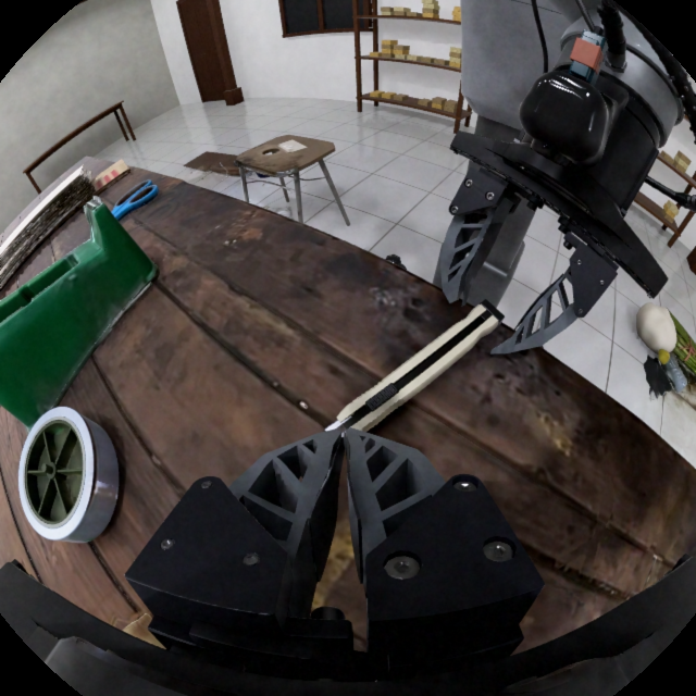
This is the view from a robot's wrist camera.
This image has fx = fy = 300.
Estimate, in the real 3D scene, the distance from the tape roll located at x=70, y=507 to the spot at pixel x=454, y=334. Estimated: 28.2 cm.
Using depth, how far is the blue scissors located at x=127, y=201 from the green tape dispenser located at x=42, y=368? About 28.5 cm, straight-line.
Please report the distance between the lens and the tape roll located at x=70, y=507. The depth is 11.7 cm.
Which one is more in the foreground, the blue scissors located at x=127, y=201 or the cream utility knife located at x=482, y=326? That would be the cream utility knife.
So how far away from us is the green tape dispenser located at x=42, y=368 in this picture? 15.8 cm, roughly.
From where the camera stands, is the spot at pixel x=507, y=574 or the spot at pixel x=454, y=334 closer? The spot at pixel x=507, y=574 is the nearer one.
Which is the far one, the spot at pixel x=122, y=299 or the spot at pixel x=64, y=294? The spot at pixel x=122, y=299, I'd say.
